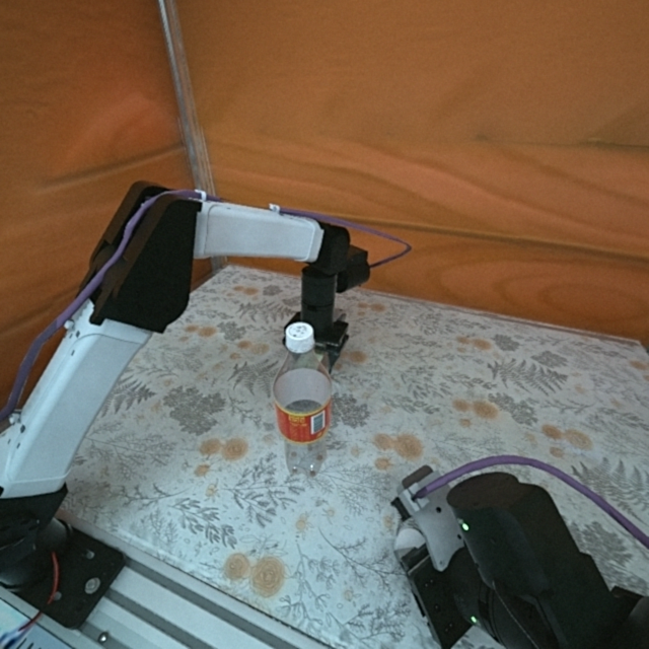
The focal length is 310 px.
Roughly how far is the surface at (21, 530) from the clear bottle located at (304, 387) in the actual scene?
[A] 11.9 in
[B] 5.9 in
A
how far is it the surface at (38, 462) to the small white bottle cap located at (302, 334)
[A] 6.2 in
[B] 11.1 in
B
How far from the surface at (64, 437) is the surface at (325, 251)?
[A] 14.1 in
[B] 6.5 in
A
